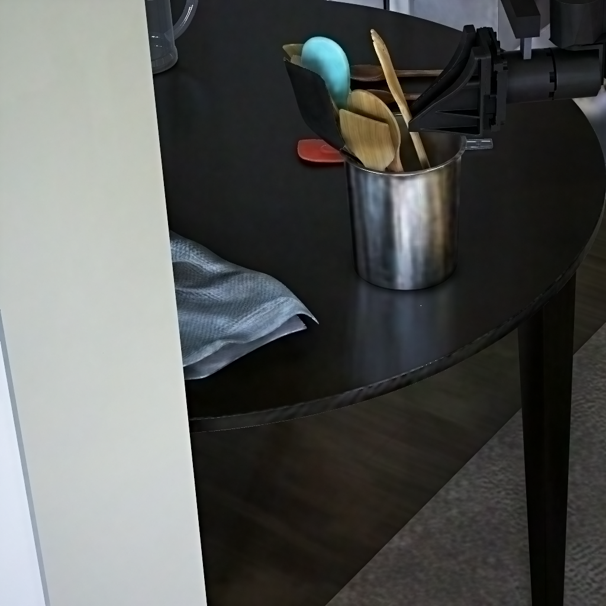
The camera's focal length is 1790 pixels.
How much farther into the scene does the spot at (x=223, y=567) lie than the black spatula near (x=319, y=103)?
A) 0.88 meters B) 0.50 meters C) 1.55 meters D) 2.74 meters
A
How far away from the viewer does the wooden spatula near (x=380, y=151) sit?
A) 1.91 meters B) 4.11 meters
A
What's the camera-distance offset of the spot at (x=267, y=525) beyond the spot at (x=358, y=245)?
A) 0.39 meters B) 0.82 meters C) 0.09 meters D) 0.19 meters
B
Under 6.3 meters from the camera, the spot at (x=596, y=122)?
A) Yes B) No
A
